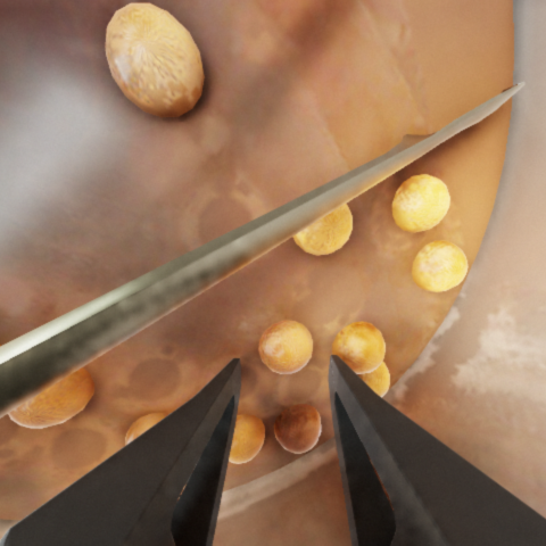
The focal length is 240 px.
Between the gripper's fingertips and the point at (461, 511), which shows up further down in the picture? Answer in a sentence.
The point at (461, 511) is further down in the picture.
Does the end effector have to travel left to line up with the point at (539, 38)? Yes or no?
no
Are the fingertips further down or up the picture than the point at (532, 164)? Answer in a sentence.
In the picture, the fingertips appear further down.
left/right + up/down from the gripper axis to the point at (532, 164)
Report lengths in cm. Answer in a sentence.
Aligning the claw with the point at (532, 164) in the tool frame takes 10.9 cm to the right and 8.4 cm up.
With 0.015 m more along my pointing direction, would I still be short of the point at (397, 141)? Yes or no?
yes
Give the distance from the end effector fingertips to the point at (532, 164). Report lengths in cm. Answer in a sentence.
Distance from the claw tips to the point at (532, 164) is estimated at 14.2 cm.
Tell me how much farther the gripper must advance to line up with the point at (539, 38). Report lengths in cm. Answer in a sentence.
Projected onto the approach axis, the distance from the fingertips to the point at (539, 38) comes to 4.2 cm.
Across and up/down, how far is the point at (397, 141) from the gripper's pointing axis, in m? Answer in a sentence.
Aligning the claw with the point at (397, 141) in the gripper frame takes 0.046 m to the right and 0.093 m up.
